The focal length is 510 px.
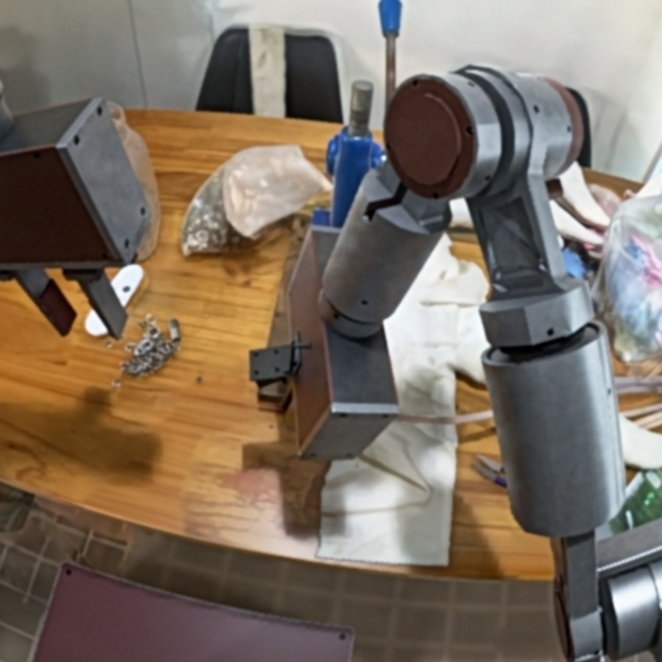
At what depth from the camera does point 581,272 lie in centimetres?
72.6

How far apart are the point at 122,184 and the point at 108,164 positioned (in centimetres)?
1.7

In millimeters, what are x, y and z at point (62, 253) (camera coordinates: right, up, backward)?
(-148, 41, -252)

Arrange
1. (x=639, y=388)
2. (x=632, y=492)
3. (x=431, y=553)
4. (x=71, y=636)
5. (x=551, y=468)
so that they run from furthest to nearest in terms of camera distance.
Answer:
(x=71, y=636)
(x=639, y=388)
(x=632, y=492)
(x=431, y=553)
(x=551, y=468)

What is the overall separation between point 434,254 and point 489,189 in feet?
1.474

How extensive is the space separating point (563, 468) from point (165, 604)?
0.846 meters

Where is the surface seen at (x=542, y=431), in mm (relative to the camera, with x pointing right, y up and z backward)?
(107, -52, -240)

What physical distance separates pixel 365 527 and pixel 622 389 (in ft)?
1.275

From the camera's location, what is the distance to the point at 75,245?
0.806 feet

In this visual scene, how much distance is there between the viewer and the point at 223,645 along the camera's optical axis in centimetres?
79.4

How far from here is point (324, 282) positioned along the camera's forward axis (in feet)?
1.020

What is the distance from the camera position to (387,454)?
1.798 ft

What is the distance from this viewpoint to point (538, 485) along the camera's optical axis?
0.815ft

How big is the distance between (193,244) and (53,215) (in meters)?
0.450

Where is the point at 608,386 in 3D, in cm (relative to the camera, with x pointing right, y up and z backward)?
(14.5, -3.1, -23.8)

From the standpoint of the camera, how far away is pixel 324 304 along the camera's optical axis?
322mm

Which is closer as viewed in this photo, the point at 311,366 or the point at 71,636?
the point at 311,366

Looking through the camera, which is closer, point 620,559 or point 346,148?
point 620,559

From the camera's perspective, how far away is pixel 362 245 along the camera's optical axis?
0.870ft

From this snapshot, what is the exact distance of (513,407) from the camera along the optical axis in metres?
0.248

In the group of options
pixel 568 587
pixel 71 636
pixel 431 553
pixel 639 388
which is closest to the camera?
pixel 568 587

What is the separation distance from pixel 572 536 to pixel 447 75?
0.832 feet

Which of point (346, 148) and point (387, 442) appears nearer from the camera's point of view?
point (346, 148)
